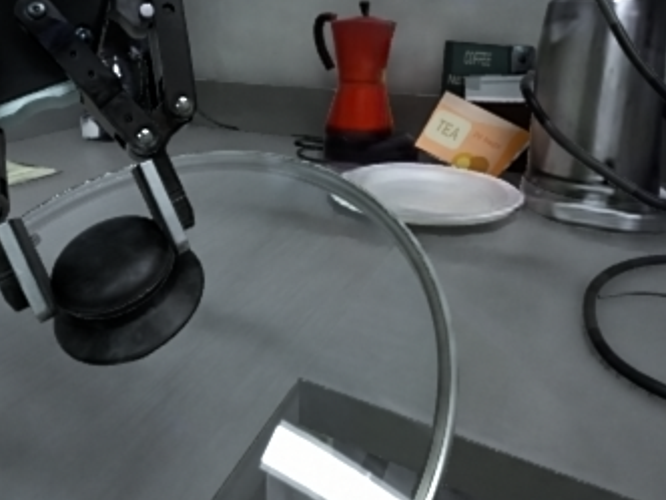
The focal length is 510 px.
closest to lens, pixel (612, 376) or pixel (39, 13): pixel (39, 13)
closest to lens, pixel (634, 213) or pixel (630, 374): pixel (630, 374)
closest to lens, pixel (520, 346) or pixel (47, 167): pixel (520, 346)
